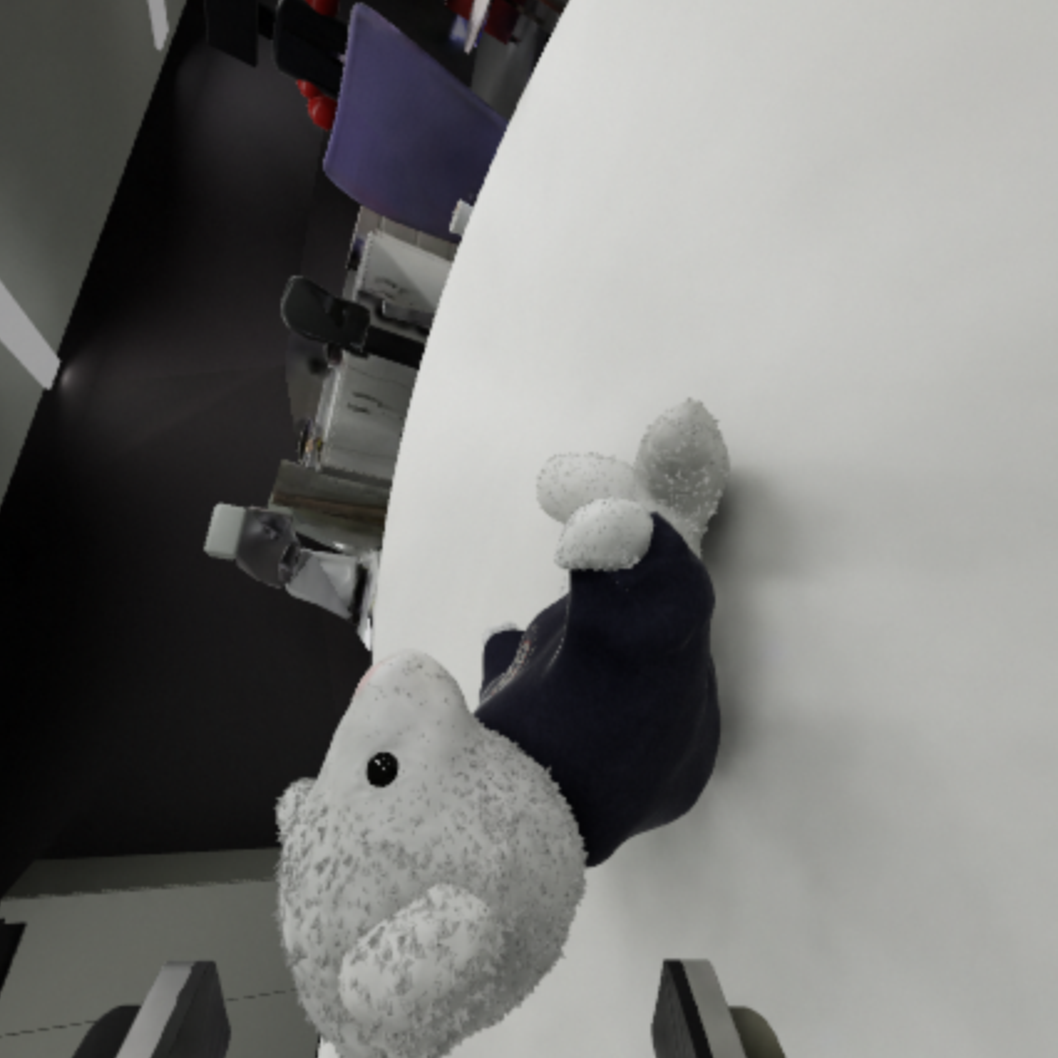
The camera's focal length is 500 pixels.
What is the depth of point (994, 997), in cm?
14.7
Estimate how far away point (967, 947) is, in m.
0.154
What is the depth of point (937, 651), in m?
0.175
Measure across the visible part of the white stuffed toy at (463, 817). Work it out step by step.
Physical span ≈ 23.0 cm
Edge pixels: (302, 1008), (707, 530)
Span in the image = √((707 − 302)² + (1008 − 530)²) = 627 px
